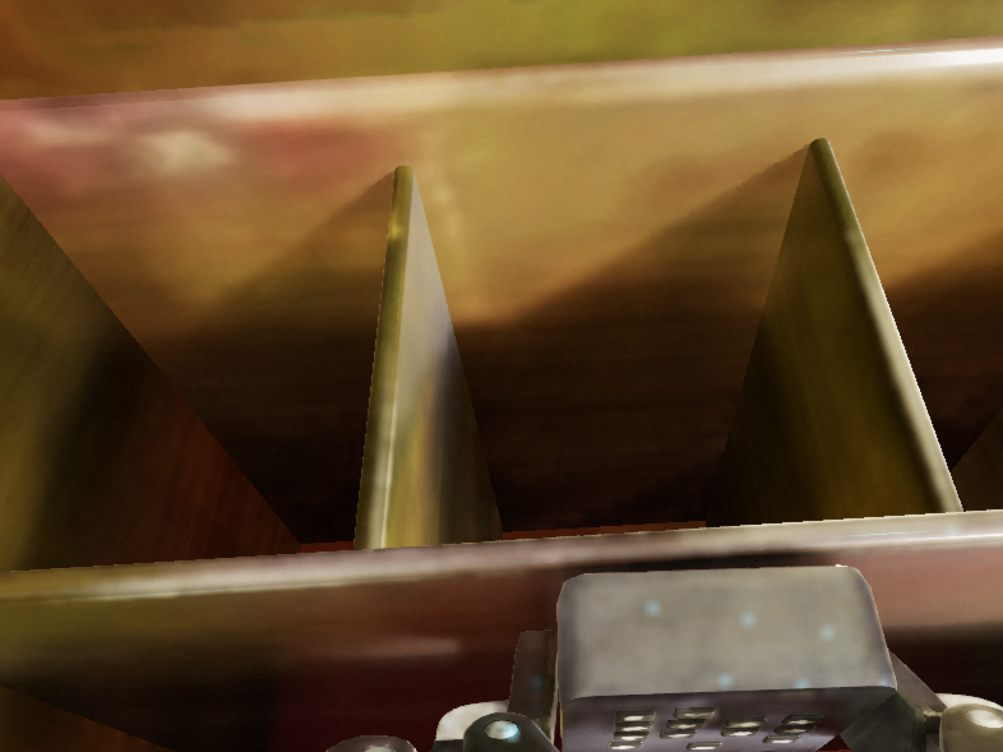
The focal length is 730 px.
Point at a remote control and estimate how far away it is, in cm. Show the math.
Pixel: (653, 707)
Edge pixels: (559, 694), (896, 682)
Size in pixels = √((896 - 559)² + (694 - 682)²) = 337 px
Physical size ≈ 5.6 cm
Depth = focal length × physical size / size in pixels = 730 × 5.6 / 337 = 12.1 cm
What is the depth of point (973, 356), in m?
0.30
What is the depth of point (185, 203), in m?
0.22
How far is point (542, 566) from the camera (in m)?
0.15
